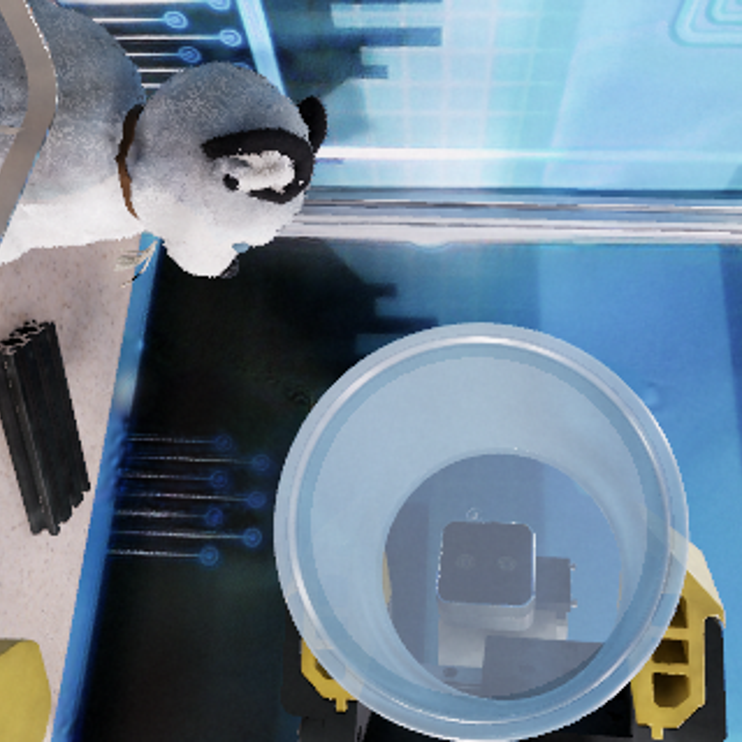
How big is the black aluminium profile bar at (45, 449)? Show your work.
True size ≈ 15.1 cm
Endpoints: (16, 329), (64, 523)
Apparent size = √((64 - 16)² + (523 - 329)²) = 200 px
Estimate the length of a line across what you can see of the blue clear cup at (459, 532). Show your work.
True size ≈ 6.4 cm
Endpoints: (273, 532), (688, 532)
Apparent size = 688 - 273 = 415 px
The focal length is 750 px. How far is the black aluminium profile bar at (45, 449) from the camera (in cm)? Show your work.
Depth = focal length × true size / apparent size = 750 × 15.1 / 200 = 56.6 cm
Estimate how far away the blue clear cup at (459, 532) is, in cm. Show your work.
Depth = focal length × true size / apparent size = 750 × 6.4 / 415 = 11.6 cm
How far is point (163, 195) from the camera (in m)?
0.396
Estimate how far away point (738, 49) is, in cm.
61.0
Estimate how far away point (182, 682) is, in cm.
67.3
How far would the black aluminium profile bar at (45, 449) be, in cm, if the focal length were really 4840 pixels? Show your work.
Depth = focal length × true size / apparent size = 4840 × 15.1 / 200 = 365.4 cm
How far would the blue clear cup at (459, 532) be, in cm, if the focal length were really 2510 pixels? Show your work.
Depth = focal length × true size / apparent size = 2510 × 6.4 / 415 = 38.7 cm
